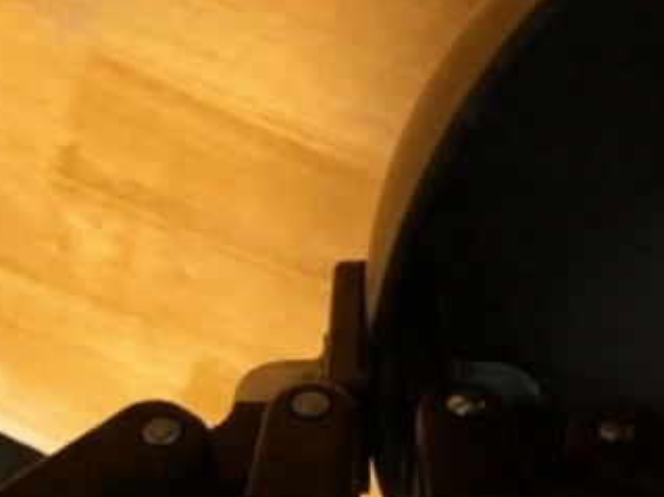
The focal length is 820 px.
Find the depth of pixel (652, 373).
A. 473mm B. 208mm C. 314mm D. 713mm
B.

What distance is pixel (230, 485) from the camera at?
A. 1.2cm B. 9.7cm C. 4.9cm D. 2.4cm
B.

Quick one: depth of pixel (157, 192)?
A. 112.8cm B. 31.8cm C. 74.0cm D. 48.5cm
B.

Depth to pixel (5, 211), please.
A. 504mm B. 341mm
B.

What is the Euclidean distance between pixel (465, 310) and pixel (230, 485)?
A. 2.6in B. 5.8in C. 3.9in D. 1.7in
C.

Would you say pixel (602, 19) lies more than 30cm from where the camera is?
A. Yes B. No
B.

